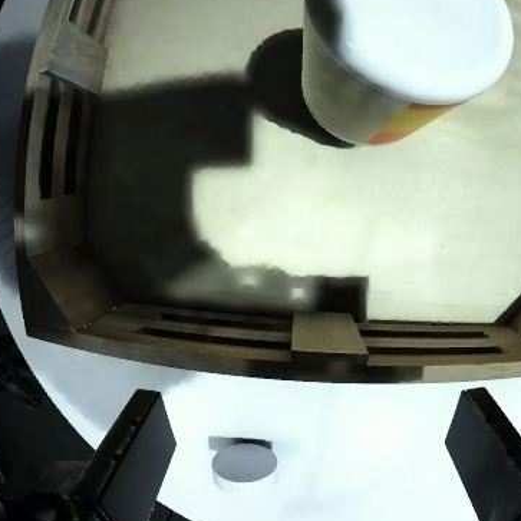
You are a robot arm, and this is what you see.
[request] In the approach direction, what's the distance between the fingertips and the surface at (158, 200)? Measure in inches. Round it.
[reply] ~3 in.
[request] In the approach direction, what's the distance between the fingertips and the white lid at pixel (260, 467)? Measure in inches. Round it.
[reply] ~2 in.
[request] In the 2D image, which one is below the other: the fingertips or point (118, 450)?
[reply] Point (118, 450).
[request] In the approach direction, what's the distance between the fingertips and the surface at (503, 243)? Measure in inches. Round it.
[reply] ~3 in.
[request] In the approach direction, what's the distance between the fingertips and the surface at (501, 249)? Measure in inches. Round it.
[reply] ~3 in.
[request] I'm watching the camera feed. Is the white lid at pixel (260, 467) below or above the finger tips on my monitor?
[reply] Below.
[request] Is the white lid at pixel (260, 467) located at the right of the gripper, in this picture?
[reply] No.
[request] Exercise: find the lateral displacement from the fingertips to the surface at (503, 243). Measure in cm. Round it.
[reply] 11 cm right.
